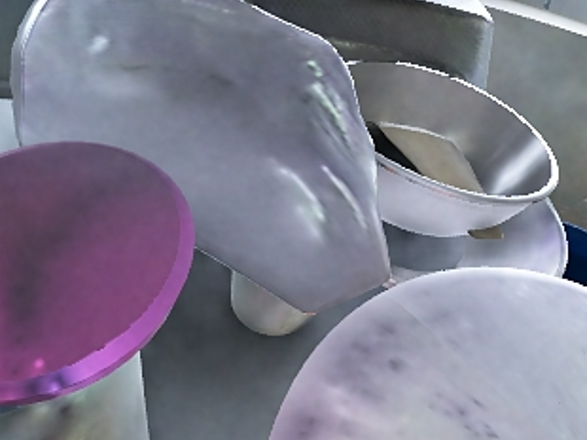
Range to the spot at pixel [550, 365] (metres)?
0.115 metres
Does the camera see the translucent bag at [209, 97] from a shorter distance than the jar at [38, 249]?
no
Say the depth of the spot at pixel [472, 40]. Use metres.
0.448 metres
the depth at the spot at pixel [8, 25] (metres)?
0.429 metres
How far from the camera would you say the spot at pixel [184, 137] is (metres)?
0.264 metres
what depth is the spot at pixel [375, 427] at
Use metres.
0.100 metres
